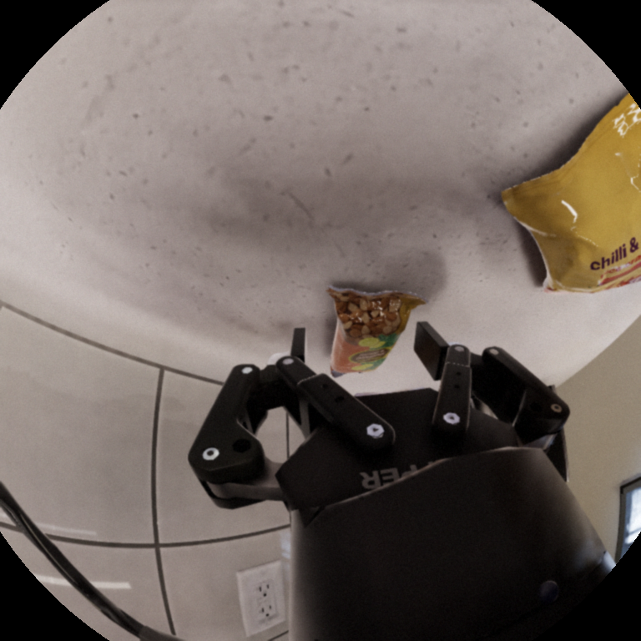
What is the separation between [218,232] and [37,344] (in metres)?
0.232

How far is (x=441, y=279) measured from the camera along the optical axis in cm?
14.1

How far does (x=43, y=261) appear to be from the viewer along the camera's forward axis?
0.313ft

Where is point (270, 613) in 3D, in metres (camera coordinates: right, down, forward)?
(-0.068, 0.399, 0.194)

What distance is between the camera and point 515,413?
0.096 meters

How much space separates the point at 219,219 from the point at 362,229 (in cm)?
6.0

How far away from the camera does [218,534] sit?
22.0 centimetres

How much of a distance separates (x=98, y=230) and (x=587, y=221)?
21.2 centimetres

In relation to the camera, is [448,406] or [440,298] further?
[440,298]

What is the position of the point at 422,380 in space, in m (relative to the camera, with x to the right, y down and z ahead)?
(0.148, 0.086, 0.357)

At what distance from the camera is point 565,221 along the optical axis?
2.60 inches

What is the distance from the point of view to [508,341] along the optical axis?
245 millimetres

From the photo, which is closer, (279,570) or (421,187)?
(421,187)

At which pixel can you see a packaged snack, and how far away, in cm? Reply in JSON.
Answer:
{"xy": [354, 344], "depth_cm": 15.5}

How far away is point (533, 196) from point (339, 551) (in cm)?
11.7

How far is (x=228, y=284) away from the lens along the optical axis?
138mm

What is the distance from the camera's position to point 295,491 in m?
0.060

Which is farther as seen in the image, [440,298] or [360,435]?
[440,298]
